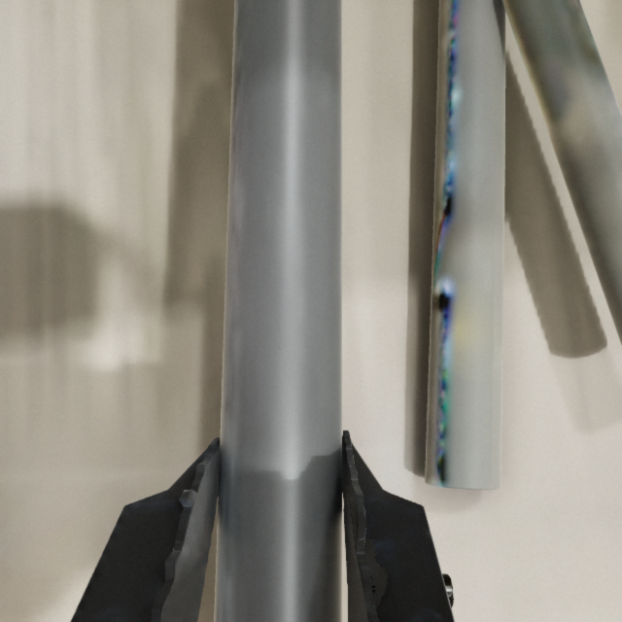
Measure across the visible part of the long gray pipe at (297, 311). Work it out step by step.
Physical size ≈ 2.6 cm
Opposite edges: (224, 311), (341, 311)
Size in the image = 341 − 224 = 117 px
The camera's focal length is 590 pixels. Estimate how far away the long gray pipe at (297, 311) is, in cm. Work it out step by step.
Depth = focal length × physical size / size in the image = 590 × 2.6 / 117 = 13.1 cm
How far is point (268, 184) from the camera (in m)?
0.126
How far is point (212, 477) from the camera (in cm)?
12.0
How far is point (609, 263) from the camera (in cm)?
18.0
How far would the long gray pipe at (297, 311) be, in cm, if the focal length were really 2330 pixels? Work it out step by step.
Depth = focal length × physical size / size in the image = 2330 × 2.6 / 117 = 51.8 cm
